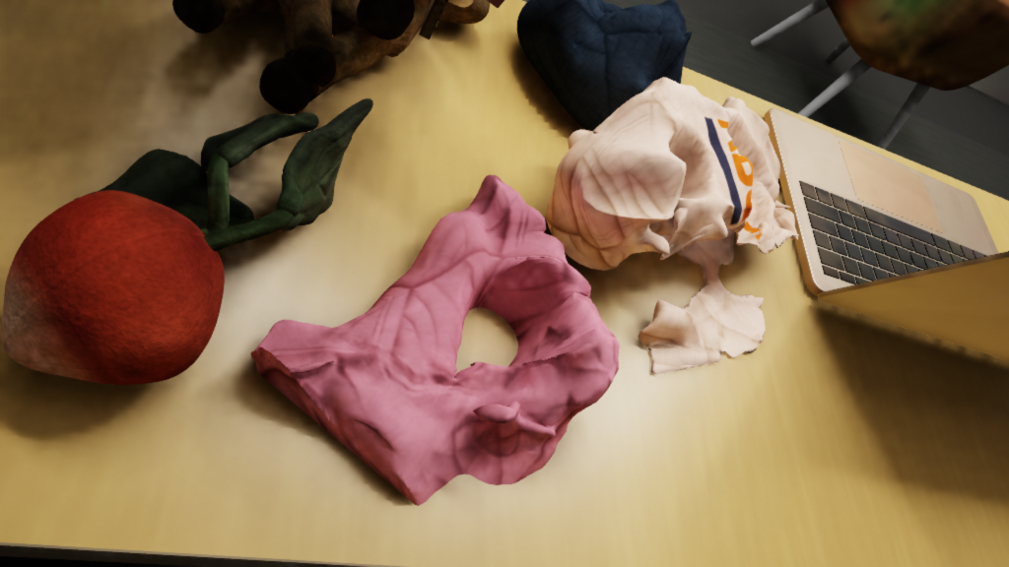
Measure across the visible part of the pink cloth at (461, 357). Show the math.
True size ≈ 15.6 cm
Opposite edges: (340, 442), (582, 274)
Size in the image = √((582 − 340)² + (442 − 274)²) = 295 px
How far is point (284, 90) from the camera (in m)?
0.37
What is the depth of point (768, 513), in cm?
41.8
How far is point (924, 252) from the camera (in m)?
0.64
